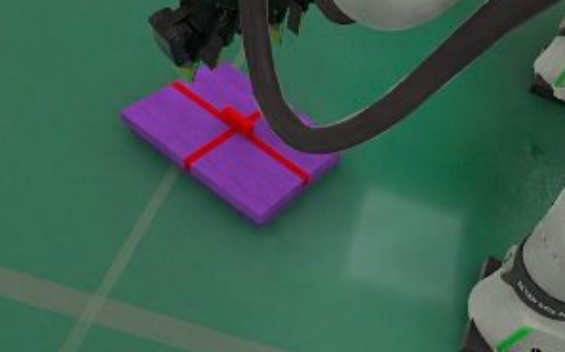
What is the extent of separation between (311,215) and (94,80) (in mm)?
449

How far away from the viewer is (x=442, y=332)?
28.97 inches

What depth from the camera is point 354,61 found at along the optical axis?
113.3 centimetres

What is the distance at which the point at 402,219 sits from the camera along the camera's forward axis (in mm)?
866

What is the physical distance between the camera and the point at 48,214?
80.4 centimetres

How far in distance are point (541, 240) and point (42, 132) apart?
29.41 inches

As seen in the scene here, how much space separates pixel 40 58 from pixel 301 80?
0.452 metres

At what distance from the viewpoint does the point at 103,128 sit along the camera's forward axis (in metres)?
0.925

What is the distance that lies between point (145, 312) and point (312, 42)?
676 mm

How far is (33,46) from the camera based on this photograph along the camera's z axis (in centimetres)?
103.6

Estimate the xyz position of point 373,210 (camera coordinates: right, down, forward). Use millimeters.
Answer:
(152, 57, 873)

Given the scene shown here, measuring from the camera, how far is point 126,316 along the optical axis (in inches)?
27.98

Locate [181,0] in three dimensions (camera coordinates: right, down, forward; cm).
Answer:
(-8.1, -14.5, 48.5)

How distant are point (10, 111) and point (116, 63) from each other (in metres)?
0.196

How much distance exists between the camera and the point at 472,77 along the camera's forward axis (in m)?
1.155

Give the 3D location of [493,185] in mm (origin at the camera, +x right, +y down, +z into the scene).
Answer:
(385, 17, 943)

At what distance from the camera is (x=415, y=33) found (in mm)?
1236

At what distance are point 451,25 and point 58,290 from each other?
1.016 metres
